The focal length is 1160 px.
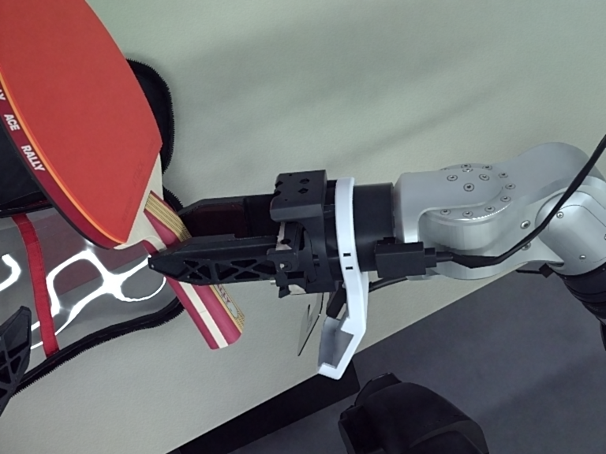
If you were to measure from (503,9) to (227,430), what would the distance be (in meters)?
0.832

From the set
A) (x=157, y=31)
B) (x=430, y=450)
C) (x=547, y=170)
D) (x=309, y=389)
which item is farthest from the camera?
(x=309, y=389)

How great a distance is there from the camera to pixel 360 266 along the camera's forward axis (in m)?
0.638

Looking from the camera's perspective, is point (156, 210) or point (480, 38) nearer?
point (156, 210)

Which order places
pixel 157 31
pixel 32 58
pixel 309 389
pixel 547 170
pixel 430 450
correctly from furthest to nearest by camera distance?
1. pixel 309 389
2. pixel 430 450
3. pixel 157 31
4. pixel 547 170
5. pixel 32 58

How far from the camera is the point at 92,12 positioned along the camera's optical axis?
66.5 cm

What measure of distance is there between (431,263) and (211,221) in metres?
0.137

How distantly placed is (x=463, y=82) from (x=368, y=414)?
478 millimetres

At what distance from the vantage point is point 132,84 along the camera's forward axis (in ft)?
2.238

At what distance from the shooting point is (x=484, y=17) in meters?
0.939

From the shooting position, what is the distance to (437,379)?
166.5 centimetres

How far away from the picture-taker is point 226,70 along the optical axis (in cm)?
90.4

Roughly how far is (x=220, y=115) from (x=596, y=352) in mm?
982

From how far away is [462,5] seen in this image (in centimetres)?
93.8

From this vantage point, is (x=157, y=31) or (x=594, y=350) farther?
(x=594, y=350)

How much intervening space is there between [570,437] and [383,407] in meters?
0.567

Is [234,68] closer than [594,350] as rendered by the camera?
Yes

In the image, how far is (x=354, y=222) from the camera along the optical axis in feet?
2.058

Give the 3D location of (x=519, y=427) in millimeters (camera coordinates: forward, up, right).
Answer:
(1667, -289, 311)

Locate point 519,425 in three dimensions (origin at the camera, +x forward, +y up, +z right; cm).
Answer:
(166.8, -28.5, 31.2)

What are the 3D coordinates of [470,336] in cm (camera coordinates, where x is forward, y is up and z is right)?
(168.2, -15.8, 24.3)

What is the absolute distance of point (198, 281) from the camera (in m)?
0.652

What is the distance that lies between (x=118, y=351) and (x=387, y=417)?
40.9 cm
